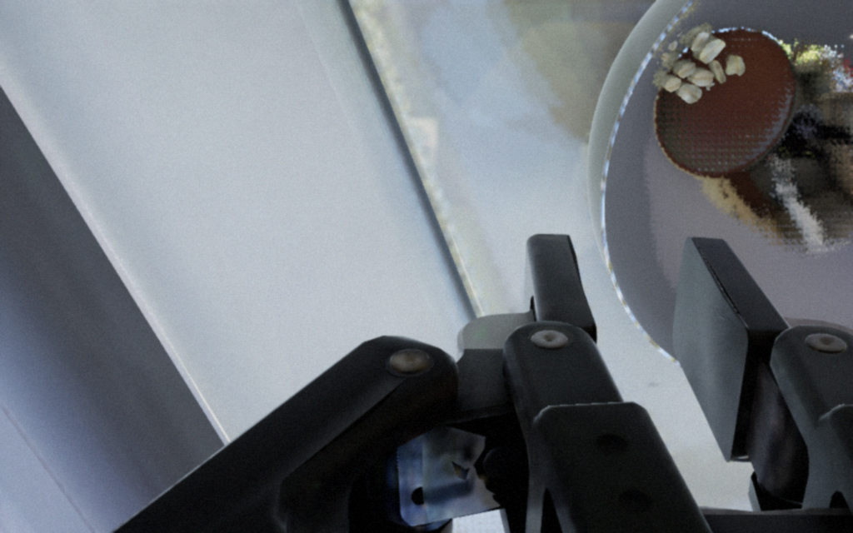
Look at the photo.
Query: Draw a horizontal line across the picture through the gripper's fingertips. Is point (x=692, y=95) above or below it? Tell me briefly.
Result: In the picture, point (x=692, y=95) is above the gripper's fingertips.
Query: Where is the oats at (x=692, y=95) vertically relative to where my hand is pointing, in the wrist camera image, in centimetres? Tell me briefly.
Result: Around 0.4 cm up, I think.
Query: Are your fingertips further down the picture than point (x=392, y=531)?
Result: No.
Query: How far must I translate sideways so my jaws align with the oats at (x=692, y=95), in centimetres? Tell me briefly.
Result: Estimate: 4.2 cm right.
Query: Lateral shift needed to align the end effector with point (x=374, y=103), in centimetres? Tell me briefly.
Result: Close to 4.9 cm left.
